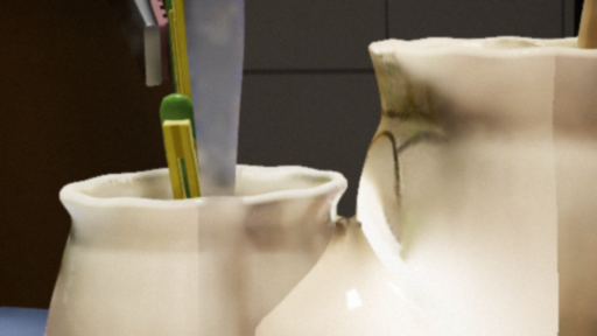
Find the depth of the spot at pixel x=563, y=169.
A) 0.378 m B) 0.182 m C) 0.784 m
A

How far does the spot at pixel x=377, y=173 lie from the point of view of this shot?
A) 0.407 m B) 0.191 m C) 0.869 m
A

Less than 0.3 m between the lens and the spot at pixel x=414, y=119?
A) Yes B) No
B

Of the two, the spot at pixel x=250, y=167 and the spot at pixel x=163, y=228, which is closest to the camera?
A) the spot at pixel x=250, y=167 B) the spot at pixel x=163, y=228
B

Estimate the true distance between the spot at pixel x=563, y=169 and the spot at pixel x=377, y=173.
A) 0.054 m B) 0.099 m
A

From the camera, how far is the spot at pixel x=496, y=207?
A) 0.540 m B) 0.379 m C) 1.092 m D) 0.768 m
B

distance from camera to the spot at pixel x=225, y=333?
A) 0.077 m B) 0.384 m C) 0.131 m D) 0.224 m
B

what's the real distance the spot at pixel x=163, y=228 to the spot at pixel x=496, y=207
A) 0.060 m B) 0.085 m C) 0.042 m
B

